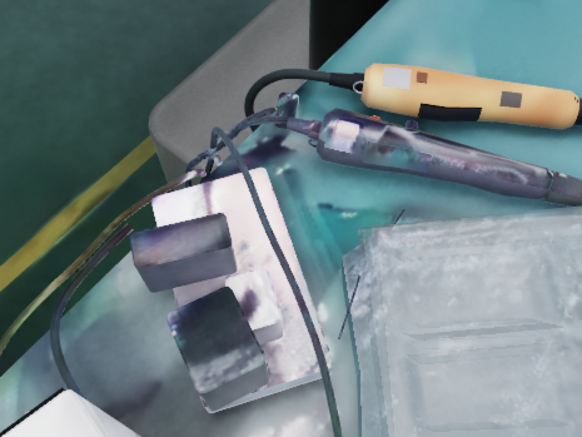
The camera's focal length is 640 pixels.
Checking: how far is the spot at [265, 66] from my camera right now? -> approx. 1188 mm
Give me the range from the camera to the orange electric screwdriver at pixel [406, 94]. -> approx. 546 mm
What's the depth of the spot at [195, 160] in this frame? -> approx. 550 mm
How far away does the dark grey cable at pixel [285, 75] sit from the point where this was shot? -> approx. 577 mm
